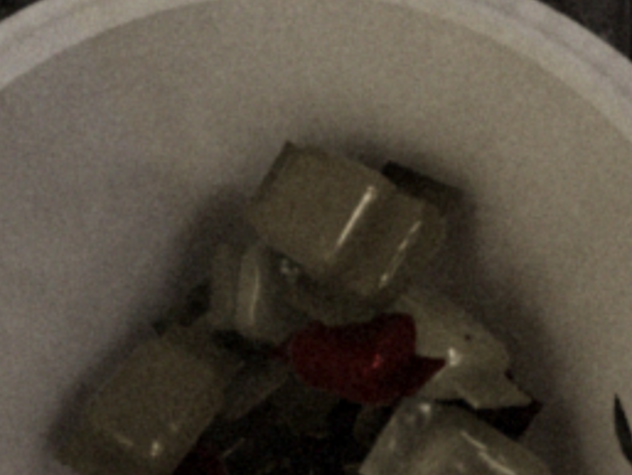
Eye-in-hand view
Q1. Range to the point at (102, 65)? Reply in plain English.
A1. Looks like 80 mm.

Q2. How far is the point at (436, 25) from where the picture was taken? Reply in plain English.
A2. About 77 mm.

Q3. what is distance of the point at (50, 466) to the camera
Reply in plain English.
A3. It's about 107 mm away.

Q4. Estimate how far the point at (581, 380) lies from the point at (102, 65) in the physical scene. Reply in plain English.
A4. 70 mm or so.

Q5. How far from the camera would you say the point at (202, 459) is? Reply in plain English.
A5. Depth: 107 mm.

